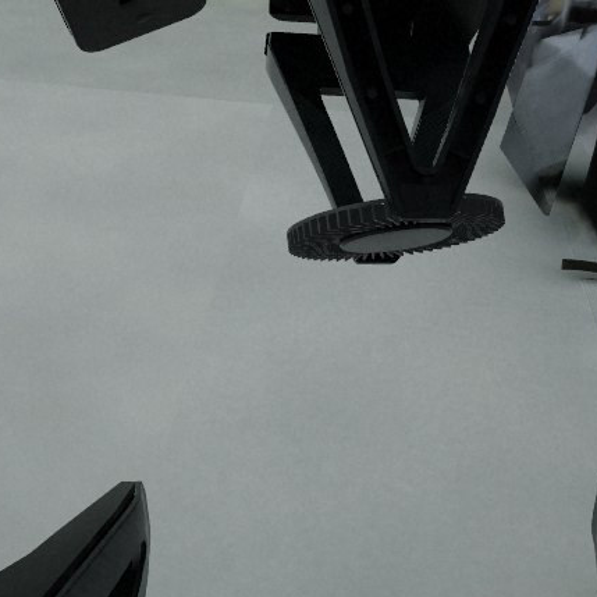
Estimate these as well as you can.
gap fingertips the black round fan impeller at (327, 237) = 7.5 centimeters
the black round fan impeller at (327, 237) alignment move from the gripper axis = left by 1.0 centimeters / up by 3.1 centimeters
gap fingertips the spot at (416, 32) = 16.5 centimeters
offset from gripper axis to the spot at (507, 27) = right by 3.2 centimeters / up by 8.1 centimeters
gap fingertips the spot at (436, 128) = 13.8 centimeters
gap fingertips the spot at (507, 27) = 11.5 centimeters
